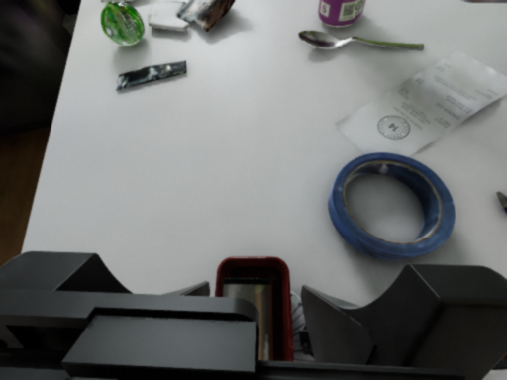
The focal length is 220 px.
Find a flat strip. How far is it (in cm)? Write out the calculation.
Pixel: (123, 82)
Opposite edges: (116, 82), (186, 65)
Size in pixels = sqrt((186 - 116)^2 + (82 - 65)^2) = 72 px
True size: about 10.9 cm
Distance = focal length * true size / size in pixels = 220 * 10.9 / 72 = 33.3 cm
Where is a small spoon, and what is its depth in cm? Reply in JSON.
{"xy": [312, 38], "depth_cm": 31.0}
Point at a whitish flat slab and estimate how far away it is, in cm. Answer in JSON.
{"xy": [168, 17], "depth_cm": 37.9}
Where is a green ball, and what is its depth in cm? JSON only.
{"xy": [129, 33], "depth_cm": 34.4}
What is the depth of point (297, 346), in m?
0.164
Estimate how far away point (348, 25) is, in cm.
32.1
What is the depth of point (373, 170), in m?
0.215
